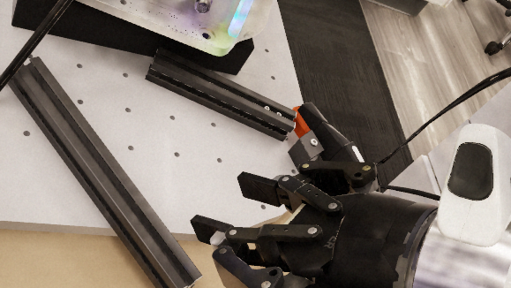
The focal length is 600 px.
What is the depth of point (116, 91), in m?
0.548
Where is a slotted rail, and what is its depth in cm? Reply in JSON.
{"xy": [124, 220], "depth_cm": 45.0}
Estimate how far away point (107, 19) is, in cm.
54.4
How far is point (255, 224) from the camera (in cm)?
54.1
